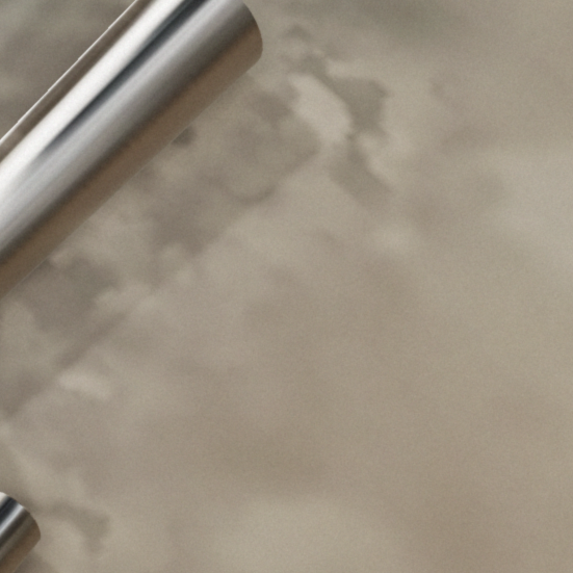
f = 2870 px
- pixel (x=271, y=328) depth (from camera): 43.4 centimetres
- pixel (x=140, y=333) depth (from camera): 43.3 centimetres
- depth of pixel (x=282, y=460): 42.0 centimetres
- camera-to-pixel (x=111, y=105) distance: 43.7 centimetres
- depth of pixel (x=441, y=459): 42.0 centimetres
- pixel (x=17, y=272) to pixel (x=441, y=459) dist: 6.9 centimetres
